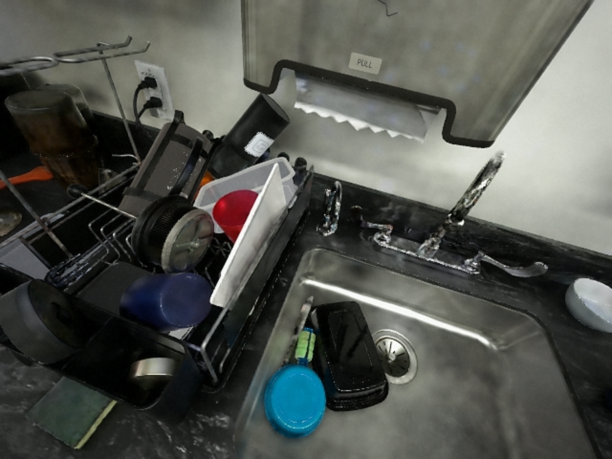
Operator: Which is the more distant of point x=442, y=337 and the black container at pixel x=357, y=355?
Robot: point x=442, y=337
Operator: Estimate, in the real 3D scene, the distance from the round black lid at pixel x=189, y=236 to the blue round utensil at pixel x=289, y=407. Use cm. No need to be exact. Write numbers in words.
Robot: thirty-five centimetres
Operator: Quick one: depth of the black dish rack at pixel x=210, y=353? Use cm. No need to be exact. Write numbers in words.
Robot: thirty-nine centimetres
